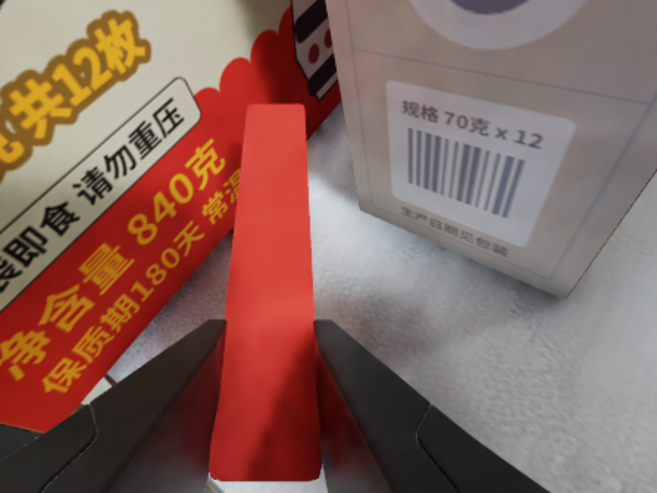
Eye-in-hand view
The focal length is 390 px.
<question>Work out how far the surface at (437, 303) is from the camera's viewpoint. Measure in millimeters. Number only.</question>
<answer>157</answer>
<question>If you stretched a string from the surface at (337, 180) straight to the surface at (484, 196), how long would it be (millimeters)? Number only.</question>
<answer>83</answer>
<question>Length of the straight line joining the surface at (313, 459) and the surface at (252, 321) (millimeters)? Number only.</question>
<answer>28</answer>
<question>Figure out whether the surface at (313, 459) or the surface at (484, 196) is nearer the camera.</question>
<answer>surface at (313, 459)</answer>
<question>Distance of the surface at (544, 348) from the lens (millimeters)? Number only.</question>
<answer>143</answer>
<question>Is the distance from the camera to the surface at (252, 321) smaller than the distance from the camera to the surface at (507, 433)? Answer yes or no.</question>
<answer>Yes</answer>
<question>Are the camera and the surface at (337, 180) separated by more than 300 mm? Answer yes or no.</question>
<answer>No</answer>
